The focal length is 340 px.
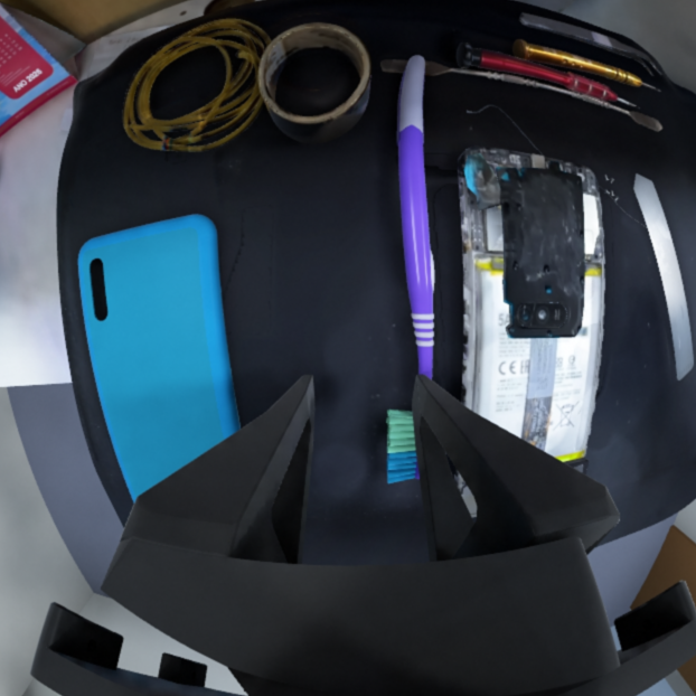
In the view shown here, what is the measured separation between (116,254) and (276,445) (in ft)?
0.38

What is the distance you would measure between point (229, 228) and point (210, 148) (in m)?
0.04

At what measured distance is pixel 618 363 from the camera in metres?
0.13

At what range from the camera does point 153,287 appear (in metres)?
0.12

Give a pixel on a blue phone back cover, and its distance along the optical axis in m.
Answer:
(166, 323), 0.122 m

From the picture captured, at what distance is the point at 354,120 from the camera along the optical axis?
111 mm

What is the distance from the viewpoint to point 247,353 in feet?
0.43

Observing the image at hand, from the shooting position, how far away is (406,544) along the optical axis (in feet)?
0.48

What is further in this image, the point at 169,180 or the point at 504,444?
the point at 169,180

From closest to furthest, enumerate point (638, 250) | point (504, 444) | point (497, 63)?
point (504, 444)
point (497, 63)
point (638, 250)

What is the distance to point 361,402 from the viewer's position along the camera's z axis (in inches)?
5.29

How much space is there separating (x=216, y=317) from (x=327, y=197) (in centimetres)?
6.2

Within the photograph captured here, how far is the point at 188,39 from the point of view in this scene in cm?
9.5

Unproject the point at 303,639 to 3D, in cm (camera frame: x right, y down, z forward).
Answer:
(-0.5, 3.5, 3.0)

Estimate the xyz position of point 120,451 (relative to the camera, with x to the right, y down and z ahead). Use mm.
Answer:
(-108, 49, 132)

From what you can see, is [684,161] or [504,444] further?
[684,161]

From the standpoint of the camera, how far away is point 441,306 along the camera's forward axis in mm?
128

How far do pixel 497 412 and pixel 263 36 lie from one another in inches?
7.55
